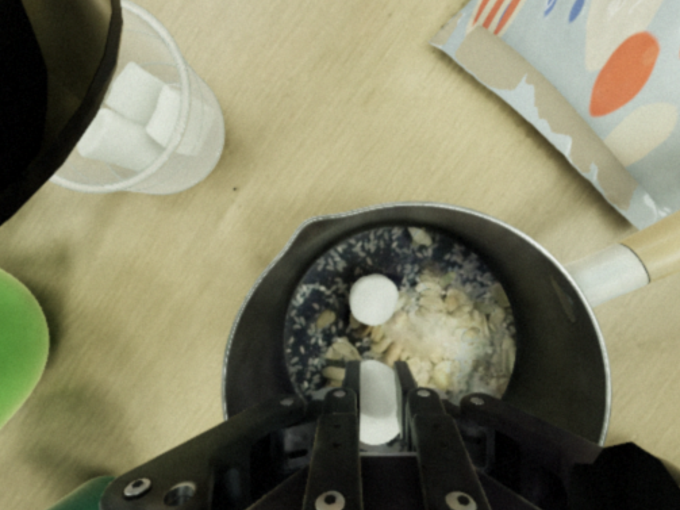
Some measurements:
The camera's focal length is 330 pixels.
Q: checking depth order, the marshmallow located at (369, 310) or pixel (180, 434) nearer the camera?
A: the marshmallow located at (369, 310)
B: pixel (180, 434)
A: A
Q: checking depth order, pixel (249, 71) or pixel (379, 318) nearer the camera?
A: pixel (379, 318)
B: pixel (249, 71)
A: A
Q: checking depth order, pixel (137, 153) or pixel (544, 387) nearer the camera?
A: pixel (137, 153)
B: pixel (544, 387)
A: B
Q: checking depth order, pixel (586, 391) or pixel (438, 107) nearer the camera?
A: pixel (438, 107)
B: pixel (586, 391)
A: B
Q: Not the pixel distance, the real one: how far is pixel (379, 318) from pixel (438, 107)?
A: 4.2cm
B: 9.3cm
C: 13.8cm
D: 6.2cm
A: C
Q: If you measured straight from pixel (544, 387) to the marshmallow located at (369, 310) with a ruler, what would you get?
A: 22.1cm
B: 10.5cm
A: B
